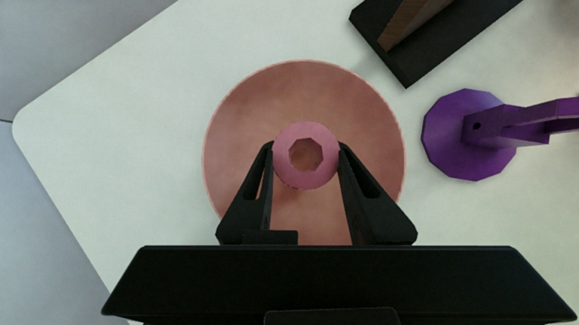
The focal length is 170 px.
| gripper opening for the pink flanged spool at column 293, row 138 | 0.041 m. |
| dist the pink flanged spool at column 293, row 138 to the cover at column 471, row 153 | 0.196 m. |
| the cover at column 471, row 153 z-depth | 0.176 m. |
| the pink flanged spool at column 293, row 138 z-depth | 0.110 m. |
